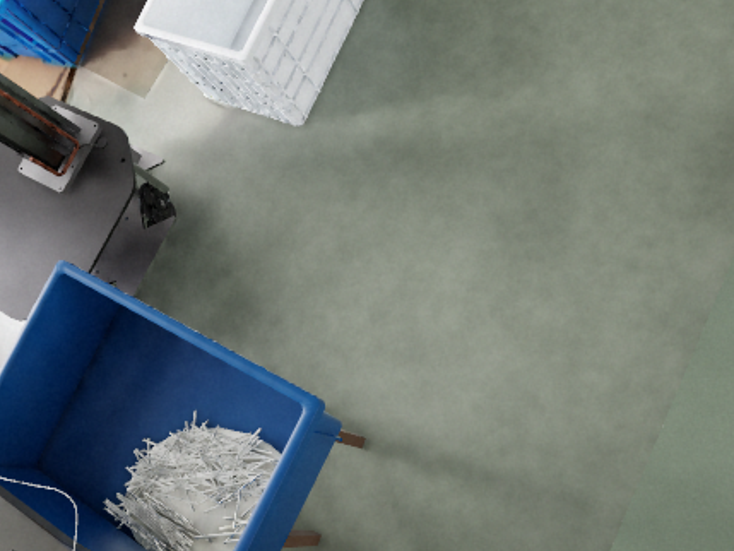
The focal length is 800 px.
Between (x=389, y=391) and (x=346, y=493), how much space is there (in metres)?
0.248

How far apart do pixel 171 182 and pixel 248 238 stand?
1.032ft

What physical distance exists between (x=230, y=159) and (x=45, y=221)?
518 mm

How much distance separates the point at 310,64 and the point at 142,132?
1.857 feet

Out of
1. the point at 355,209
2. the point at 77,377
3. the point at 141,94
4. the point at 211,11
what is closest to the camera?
the point at 77,377

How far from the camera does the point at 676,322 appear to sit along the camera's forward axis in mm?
1676

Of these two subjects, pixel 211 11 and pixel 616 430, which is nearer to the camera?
pixel 616 430

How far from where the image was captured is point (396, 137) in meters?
1.999

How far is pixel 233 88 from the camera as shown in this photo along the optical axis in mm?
2035

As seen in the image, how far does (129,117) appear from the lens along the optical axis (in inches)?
90.64

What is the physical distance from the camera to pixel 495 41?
78.13 inches

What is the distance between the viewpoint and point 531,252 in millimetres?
1811

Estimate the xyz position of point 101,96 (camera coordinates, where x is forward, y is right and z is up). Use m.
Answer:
(2.360, -0.798, 0.539)

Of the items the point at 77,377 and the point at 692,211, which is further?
the point at 692,211

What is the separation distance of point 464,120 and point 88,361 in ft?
3.426

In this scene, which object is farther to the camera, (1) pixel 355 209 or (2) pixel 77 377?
(1) pixel 355 209

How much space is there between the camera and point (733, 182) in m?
1.718

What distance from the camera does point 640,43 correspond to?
1865 mm

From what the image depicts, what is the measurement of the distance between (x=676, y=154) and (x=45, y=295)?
1319 mm

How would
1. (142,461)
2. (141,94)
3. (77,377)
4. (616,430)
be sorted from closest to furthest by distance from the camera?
1. (142,461)
2. (77,377)
3. (616,430)
4. (141,94)

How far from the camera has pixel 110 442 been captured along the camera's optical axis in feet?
4.652

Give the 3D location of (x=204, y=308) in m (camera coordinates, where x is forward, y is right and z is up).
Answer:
(2.041, -0.419, -0.086)

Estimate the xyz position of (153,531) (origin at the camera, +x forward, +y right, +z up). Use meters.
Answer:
(1.328, -0.361, -0.432)
